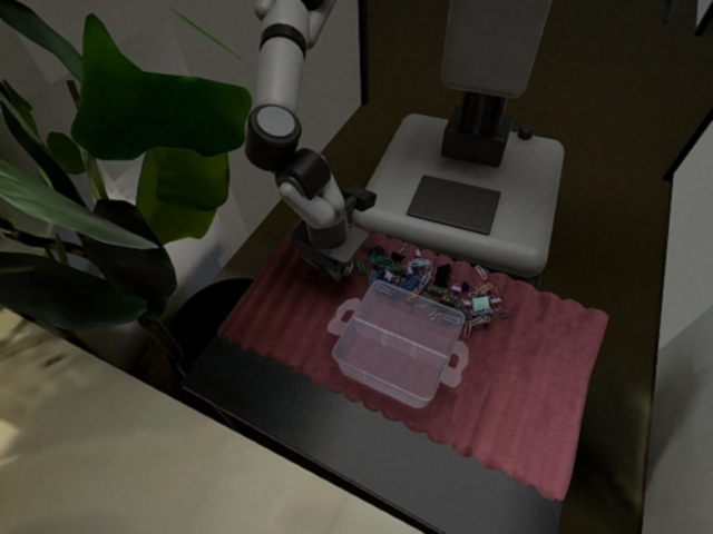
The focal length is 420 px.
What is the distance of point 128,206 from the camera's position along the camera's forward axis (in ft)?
1.459

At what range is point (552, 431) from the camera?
549mm

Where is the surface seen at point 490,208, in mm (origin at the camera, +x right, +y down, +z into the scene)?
(321, -140, 1013)

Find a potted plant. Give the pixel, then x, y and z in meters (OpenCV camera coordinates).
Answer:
[123,244], at (-0.144, -0.014, 0.261)

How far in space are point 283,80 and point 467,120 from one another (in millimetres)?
640

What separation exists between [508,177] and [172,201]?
0.886 meters

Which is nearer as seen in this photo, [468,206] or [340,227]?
[340,227]

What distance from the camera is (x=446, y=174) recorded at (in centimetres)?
110.3

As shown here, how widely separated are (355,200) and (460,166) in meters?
0.576

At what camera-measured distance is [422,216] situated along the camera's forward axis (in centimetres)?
100.7

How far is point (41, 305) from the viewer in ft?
0.978

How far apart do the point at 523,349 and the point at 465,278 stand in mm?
145

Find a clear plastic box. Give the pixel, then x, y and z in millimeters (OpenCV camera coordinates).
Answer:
(404,325), at (73, 89, 642)

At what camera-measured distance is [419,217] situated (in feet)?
3.311

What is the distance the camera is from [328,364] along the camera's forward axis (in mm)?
614

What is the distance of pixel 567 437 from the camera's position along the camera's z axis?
0.541 meters

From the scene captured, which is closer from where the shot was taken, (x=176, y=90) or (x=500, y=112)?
(x=176, y=90)

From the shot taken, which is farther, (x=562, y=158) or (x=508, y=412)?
(x=562, y=158)

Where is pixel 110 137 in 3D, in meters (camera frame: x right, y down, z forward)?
(-0.204, -0.108, 0.352)
